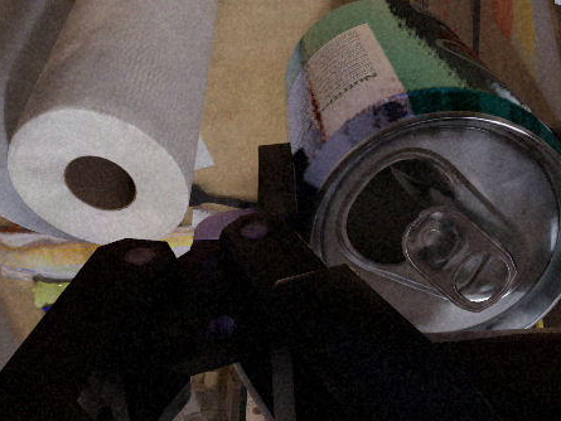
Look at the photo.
- If I'm looking through this camera, how far away is the paper towel roll at pixel [56, 124]? Give it in m.
- Approximately 0.422 m.
- What's the range from the camera to pixel [133, 252]? Give it in m.
- The camera is 0.117 m from pixel [133, 252].
- camera to pixel [304, 383] distance pls
Give it in m.
- 0.101 m or so.
- Compute the depth of pixel [53, 405] in camera coordinates. Give it in m.
- 0.086 m from the camera.
- Pick the nearer of pixel [344, 330] and pixel [462, 227].
- Pixel [344, 330] is in front.
- If I'm looking through this camera, how far away is pixel [435, 388]? Give it in m.
- Approximately 0.080 m.
- Tell me how far it is between the paper towel roll at pixel [56, 124] and pixel [133, 252]. Give it in m.
- roughly 0.328 m
